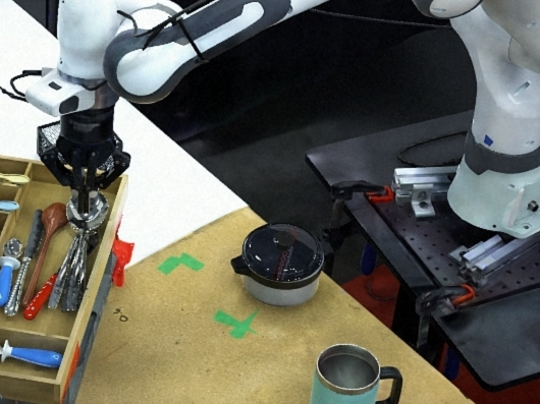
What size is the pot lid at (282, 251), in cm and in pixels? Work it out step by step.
True size ≈ 12.2 cm
Endpoints: (242, 251), (322, 251)
Size in the image = 322 − 242 = 80 px
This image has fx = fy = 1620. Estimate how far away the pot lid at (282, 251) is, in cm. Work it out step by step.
Distance from the camera = focal length × true size / size in the image = 1620 × 12.2 / 80 = 247.1 cm
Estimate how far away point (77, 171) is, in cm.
226.3
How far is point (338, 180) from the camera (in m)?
2.688
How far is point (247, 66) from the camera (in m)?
3.959
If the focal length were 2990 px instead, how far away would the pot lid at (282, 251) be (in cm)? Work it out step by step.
Distance from the camera = focal length × true size / size in the image = 2990 × 12.2 / 80 = 456.0 cm
